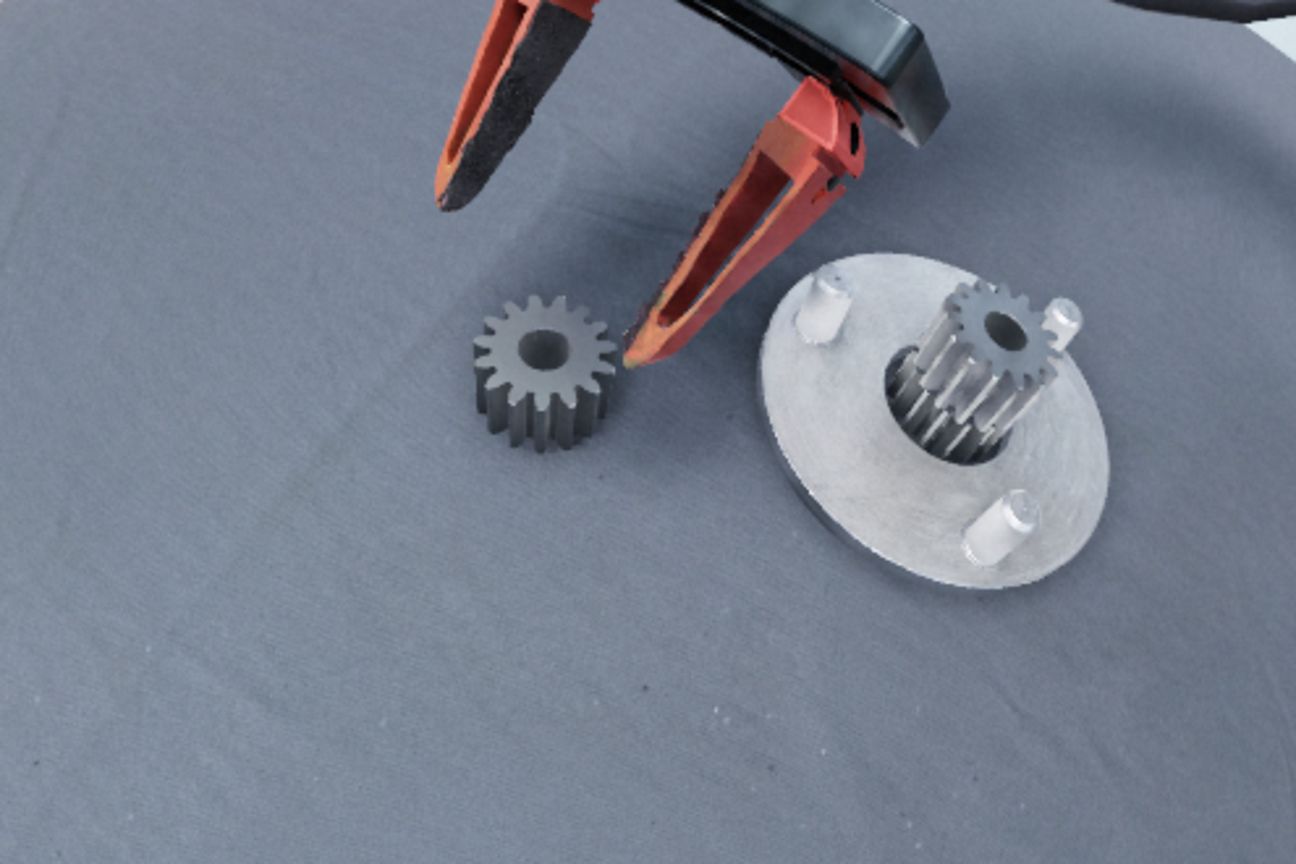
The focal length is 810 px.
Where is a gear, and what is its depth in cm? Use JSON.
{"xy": [569, 388], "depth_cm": 22.9}
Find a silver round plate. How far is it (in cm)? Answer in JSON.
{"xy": [807, 386], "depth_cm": 26.0}
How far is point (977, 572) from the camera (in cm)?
23.4
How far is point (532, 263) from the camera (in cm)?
28.3
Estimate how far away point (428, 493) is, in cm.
23.7
